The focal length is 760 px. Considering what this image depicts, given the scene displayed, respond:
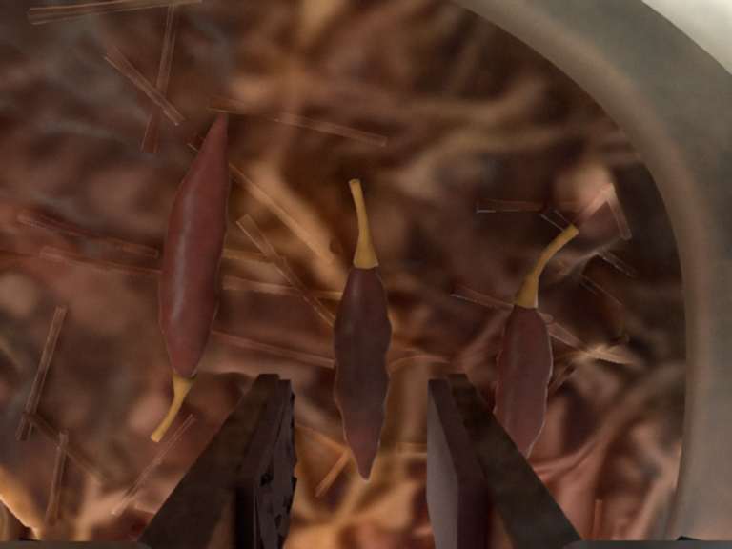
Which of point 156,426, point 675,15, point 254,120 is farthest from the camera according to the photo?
point 156,426

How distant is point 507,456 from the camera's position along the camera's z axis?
0.089 meters

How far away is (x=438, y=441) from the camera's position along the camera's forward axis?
0.106 meters

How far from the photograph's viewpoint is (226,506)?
0.078m

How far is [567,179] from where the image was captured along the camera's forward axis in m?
0.130

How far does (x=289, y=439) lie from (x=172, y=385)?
0.129 feet

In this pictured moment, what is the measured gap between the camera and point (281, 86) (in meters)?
0.124

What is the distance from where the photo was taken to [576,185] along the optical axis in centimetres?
13.1

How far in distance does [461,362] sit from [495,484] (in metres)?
0.076

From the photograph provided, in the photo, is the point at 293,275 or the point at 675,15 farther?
the point at 293,275

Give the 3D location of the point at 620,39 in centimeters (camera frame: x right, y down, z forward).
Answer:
(3.4, -3.2, 10.2)

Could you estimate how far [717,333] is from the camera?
0.149 metres

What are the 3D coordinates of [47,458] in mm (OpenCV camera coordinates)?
(-64, 37, 153)

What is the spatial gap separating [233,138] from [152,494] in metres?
0.077

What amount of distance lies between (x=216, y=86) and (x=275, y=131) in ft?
0.041

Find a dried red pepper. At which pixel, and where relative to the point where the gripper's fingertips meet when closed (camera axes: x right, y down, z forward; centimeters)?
(359, 360), offset (-0.1, -1.2, 0.7)

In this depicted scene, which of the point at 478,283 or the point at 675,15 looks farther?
the point at 478,283

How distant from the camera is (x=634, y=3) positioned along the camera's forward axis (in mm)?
86
